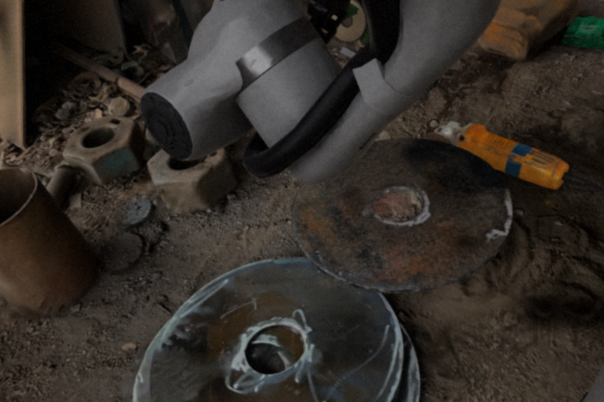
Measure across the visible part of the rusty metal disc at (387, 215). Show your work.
Real span: about 36.8 cm
Edges: (291, 215), (513, 215)
Span in the image = 513 - 291 = 222 px
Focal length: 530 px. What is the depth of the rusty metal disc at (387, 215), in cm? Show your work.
Distance = focal length * real span / span in the image = 530 * 36.8 / 222 = 87.9 cm
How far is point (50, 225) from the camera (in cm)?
85.9
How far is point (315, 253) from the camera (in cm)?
85.7
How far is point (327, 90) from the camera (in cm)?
41.1
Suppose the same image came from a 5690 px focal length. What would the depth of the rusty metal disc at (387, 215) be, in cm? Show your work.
Distance = focal length * real span / span in the image = 5690 * 36.8 / 222 = 943.2 cm
